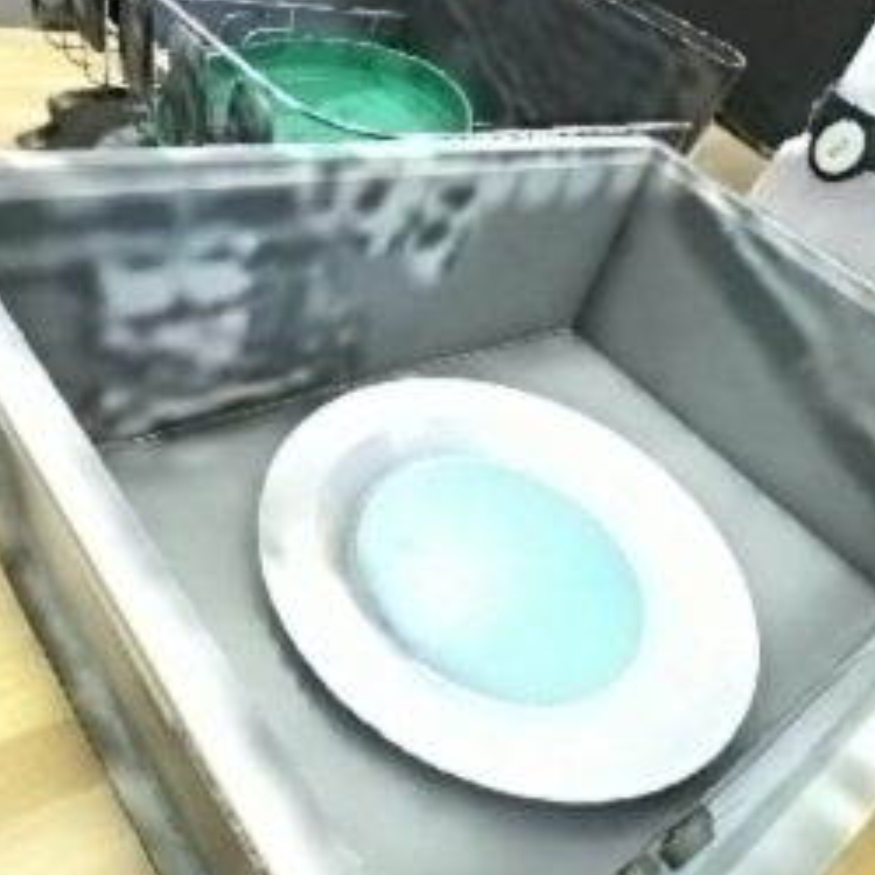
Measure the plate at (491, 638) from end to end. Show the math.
Physical size ≈ 22.3 cm
Opposite edges: (269, 471), (746, 710)
Size in the image = √((746 - 269)² + (710 - 471)²) = 534 px
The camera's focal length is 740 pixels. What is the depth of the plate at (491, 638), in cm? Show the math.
Depth = focal length · physical size / size in the image = 740 · 22.3 / 534 = 30.9 cm
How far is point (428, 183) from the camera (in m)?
0.34
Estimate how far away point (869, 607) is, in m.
0.40
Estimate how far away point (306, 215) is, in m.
0.31
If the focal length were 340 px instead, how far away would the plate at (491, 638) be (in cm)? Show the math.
Depth = focal length · physical size / size in the image = 340 · 22.3 / 534 = 14.2 cm
